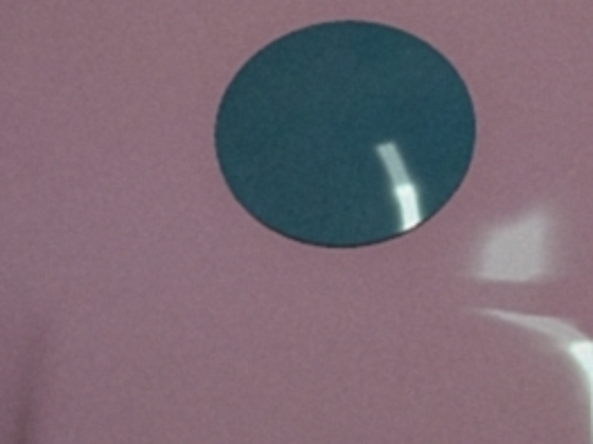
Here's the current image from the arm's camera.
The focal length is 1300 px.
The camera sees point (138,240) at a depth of 10.6 cm.
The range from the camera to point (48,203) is 10.8 cm.
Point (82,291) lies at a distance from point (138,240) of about 0.6 cm.
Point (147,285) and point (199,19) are 2.5 cm apart.
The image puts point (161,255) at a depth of 10.5 cm.
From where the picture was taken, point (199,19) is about 11.5 cm away.
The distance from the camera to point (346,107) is 10.6 cm.
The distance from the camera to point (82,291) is 10.5 cm.
